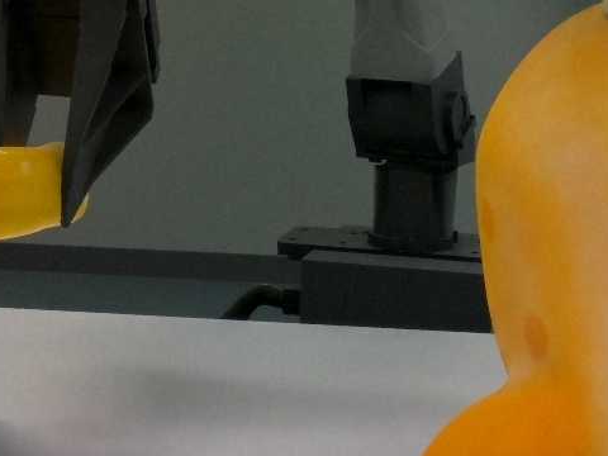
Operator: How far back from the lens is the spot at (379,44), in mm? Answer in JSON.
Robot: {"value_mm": 1044}
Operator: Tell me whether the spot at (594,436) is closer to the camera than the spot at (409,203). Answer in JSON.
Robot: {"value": true}
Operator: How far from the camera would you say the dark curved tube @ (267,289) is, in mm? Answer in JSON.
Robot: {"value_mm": 1195}
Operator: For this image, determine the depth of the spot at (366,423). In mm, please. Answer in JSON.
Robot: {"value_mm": 718}
